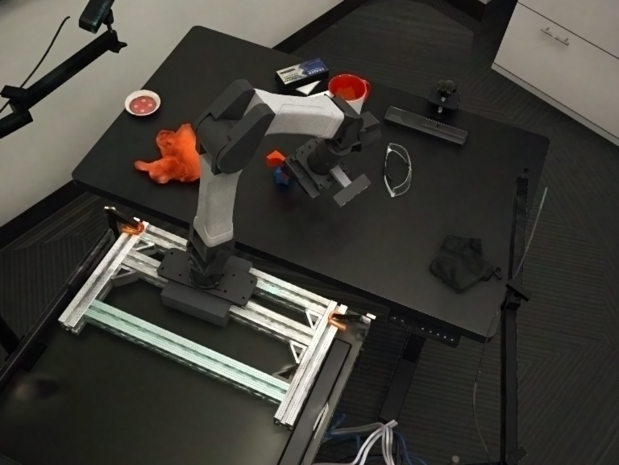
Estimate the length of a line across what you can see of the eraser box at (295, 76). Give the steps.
True size ≈ 13.5 cm
Edges: (277, 82), (327, 66)
Size in pixels = √((327 − 277)² + (82 − 66)²) = 52 px
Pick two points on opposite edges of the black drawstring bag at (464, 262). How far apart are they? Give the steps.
True size ≈ 11.8 cm
Edges: (442, 240), (481, 280)
Size in pixels = √((481 − 442)² + (280 − 240)²) = 56 px
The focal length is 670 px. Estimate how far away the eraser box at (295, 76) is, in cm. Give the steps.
Depth = focal length × true size ÷ size in pixels = 670 × 13.5 ÷ 52 = 173.9 cm
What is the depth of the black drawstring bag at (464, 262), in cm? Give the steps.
Depth = focal length × true size ÷ size in pixels = 670 × 11.8 ÷ 56 = 141.2 cm
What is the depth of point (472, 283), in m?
1.382
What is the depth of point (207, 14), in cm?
242.7
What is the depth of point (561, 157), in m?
2.743
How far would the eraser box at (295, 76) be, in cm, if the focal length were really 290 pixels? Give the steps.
Depth = focal length × true size ÷ size in pixels = 290 × 13.5 ÷ 52 = 75.3 cm
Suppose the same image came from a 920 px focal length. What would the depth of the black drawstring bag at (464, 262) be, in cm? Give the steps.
Depth = focal length × true size ÷ size in pixels = 920 × 11.8 ÷ 56 = 193.9 cm
